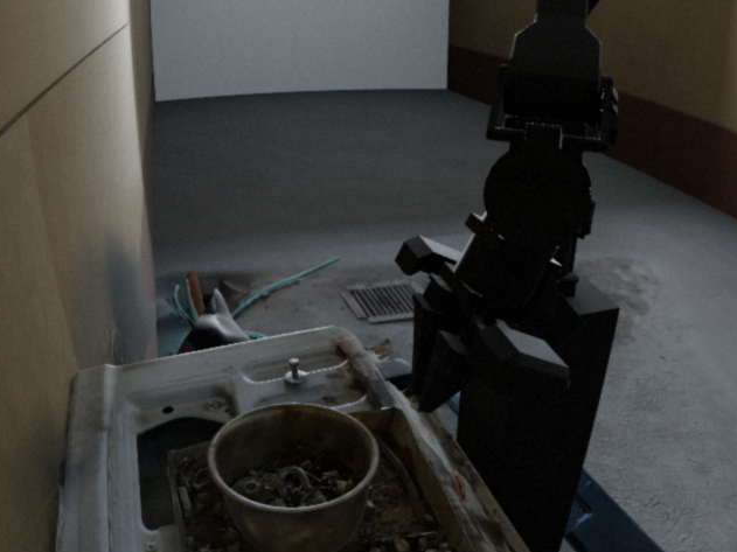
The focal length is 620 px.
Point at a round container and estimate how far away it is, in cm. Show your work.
Position in the image: (229, 456)
Opposite edges: (206, 453), (366, 502)
Size in the image = √((366 - 206)² + (502 - 453)²) = 167 px
Actual size ≈ 13.2 cm
Depth = focal length · actual size / size in the image = 620 · 13.2 / 167 = 49.0 cm
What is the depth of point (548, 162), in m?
0.32
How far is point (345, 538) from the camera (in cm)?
47.8
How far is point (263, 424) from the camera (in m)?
0.53
